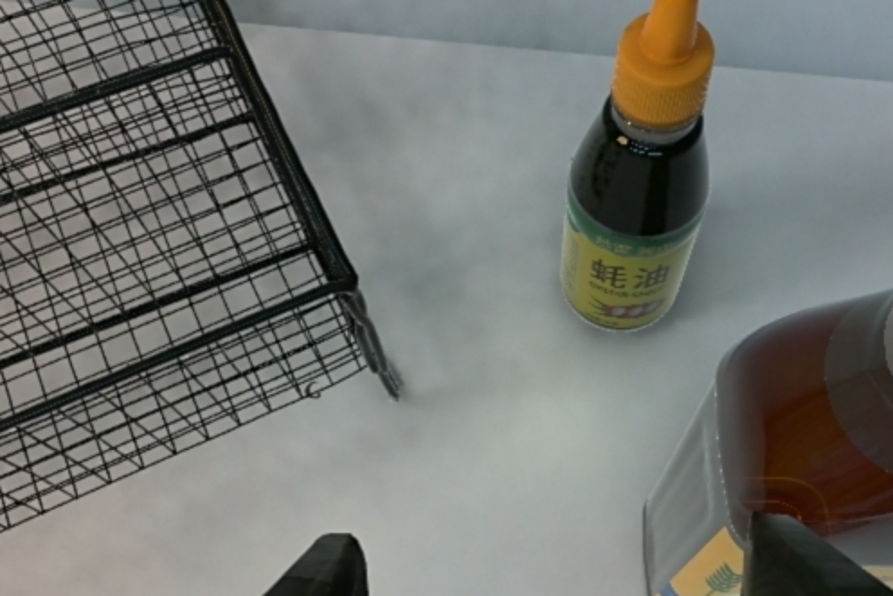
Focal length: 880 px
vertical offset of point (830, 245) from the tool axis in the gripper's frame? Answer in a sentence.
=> The gripper should go 1.0 in down.
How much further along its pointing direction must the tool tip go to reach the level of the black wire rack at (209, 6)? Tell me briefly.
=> 10.5 in.
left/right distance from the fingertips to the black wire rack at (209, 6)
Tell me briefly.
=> Roughly 4.7 in left.
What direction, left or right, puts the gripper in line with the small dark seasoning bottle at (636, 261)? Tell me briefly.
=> right
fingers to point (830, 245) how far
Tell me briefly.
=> About 13.8 in.
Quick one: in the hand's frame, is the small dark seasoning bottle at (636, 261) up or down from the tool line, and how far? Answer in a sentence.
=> You'd move 0.5 in down.
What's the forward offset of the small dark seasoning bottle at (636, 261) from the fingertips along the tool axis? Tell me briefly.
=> Close to 9.2 in.
